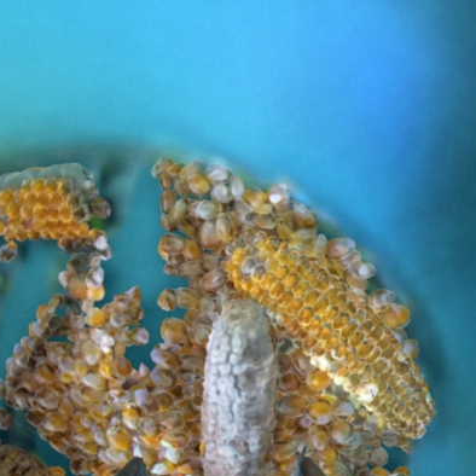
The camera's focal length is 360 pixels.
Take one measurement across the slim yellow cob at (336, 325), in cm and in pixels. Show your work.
Actual span ≈ 2.7 cm
Edge pixels: (310, 355), (362, 298)
Span in pixels = √((362 - 310)² + (355 - 298)²) = 77 px
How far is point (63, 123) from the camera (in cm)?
12.7
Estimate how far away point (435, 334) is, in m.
0.124
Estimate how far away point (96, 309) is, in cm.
14.0
